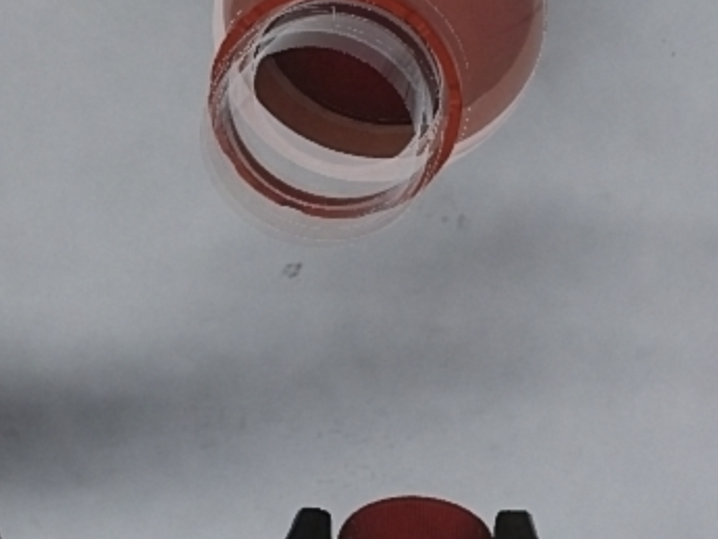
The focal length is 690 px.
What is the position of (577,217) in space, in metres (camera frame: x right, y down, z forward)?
(0.114, -0.029, 0.351)

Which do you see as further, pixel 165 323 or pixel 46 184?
pixel 165 323

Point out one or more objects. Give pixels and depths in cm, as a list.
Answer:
- orange soda bottle [323,132]: 14.9 cm

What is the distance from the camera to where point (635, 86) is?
0.324 metres

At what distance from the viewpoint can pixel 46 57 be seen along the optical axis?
0.277 meters

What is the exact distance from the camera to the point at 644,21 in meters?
0.309

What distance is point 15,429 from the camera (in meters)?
0.350

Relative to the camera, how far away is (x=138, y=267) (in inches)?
12.80

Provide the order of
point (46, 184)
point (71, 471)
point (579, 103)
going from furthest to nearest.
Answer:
point (71, 471)
point (579, 103)
point (46, 184)

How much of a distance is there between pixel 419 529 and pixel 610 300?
0.300 metres

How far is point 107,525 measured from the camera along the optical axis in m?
0.388

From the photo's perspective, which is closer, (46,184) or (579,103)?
(46,184)

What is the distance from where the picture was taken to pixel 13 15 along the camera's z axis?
0.266m

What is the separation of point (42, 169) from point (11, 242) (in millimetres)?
40

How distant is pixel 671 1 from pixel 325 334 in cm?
24.5

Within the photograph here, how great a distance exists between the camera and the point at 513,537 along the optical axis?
0.107 m

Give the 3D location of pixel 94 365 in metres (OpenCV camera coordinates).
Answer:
(-0.138, 0.047, 0.343)

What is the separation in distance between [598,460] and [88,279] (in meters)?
0.336
